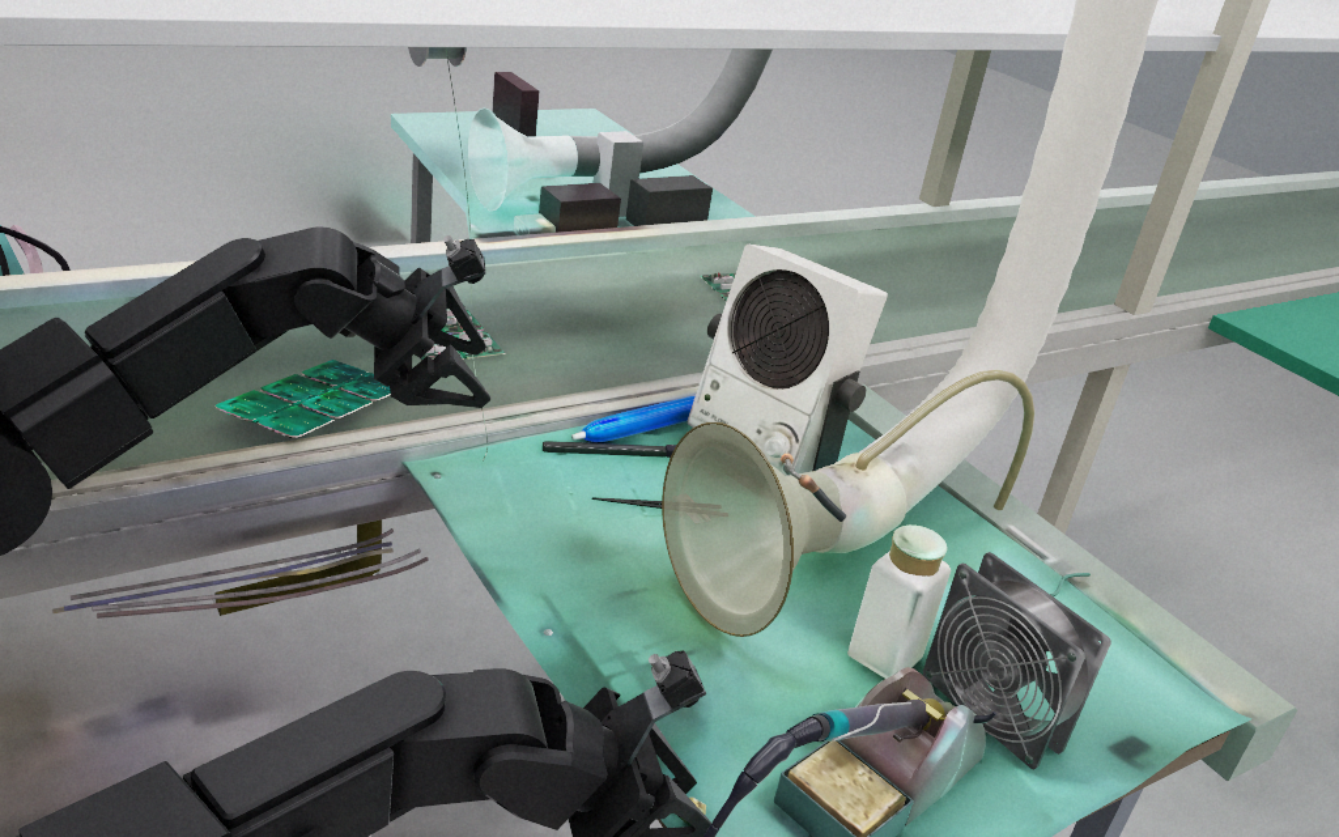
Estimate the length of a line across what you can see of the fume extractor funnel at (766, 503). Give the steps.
Physical size ≈ 13.9 cm
Edge pixels: (703, 423), (804, 552)
Size in the image = √((804 − 703)² + (552 − 423)²) = 164 px
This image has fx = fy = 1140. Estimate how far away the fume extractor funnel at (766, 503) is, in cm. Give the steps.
Distance from the camera = focal length × physical size / size in the image = 1140 × 13.9 / 164 = 96.6 cm
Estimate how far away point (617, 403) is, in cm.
128.9
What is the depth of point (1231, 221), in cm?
232.2
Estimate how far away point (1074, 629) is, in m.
0.891
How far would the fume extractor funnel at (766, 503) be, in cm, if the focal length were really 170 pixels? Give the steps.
Distance from the camera = focal length × physical size / size in the image = 170 × 13.9 / 164 = 14.4 cm
